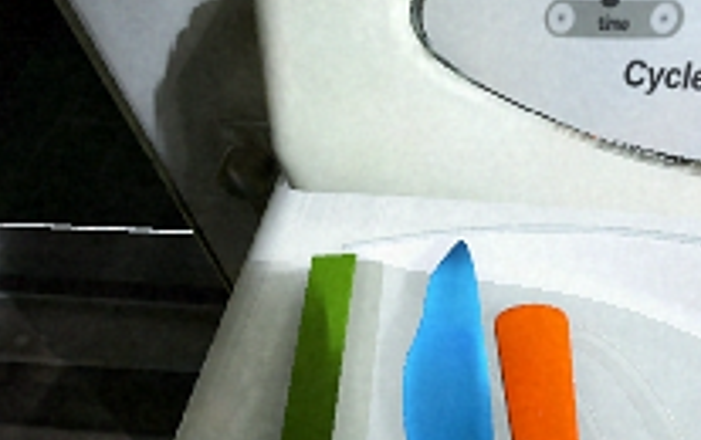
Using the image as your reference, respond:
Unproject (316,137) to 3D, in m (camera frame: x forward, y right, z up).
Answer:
(0.238, -0.009, 0.027)

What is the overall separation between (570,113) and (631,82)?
0.020 m

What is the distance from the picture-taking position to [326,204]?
0.256 meters

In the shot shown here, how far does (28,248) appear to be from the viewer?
4.741ft

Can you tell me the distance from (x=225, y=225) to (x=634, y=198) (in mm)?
719

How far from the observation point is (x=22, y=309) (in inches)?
53.38

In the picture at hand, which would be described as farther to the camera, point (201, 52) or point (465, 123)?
point (201, 52)

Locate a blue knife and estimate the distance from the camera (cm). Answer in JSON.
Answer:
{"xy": [445, 357], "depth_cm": 19.6}

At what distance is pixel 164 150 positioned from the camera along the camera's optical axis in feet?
2.653

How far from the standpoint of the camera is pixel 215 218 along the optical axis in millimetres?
894

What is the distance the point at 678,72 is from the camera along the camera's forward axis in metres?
0.190

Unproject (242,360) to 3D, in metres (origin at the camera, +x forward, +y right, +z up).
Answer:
(0.223, -0.031, -0.044)

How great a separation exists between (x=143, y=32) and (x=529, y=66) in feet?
1.782

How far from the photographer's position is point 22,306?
4.464 feet

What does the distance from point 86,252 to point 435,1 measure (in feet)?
4.319

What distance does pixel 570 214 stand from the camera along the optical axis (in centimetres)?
23.2
